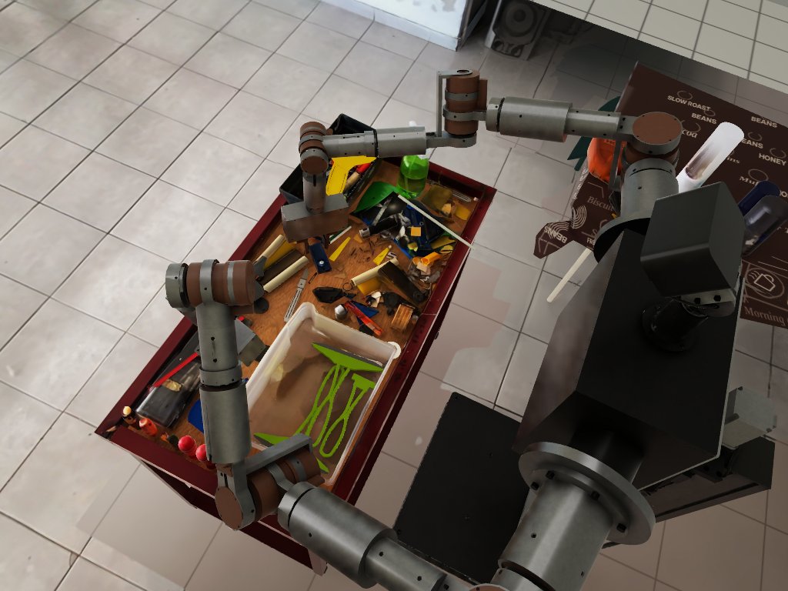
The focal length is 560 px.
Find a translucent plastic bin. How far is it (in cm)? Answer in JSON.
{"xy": [299, 382], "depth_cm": 121.2}
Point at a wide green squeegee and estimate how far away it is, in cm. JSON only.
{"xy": [345, 361], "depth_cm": 123.3}
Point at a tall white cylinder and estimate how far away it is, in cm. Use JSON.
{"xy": [716, 155], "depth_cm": 143.8}
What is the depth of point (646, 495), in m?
0.987
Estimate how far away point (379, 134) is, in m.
1.122
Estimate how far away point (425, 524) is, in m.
1.540
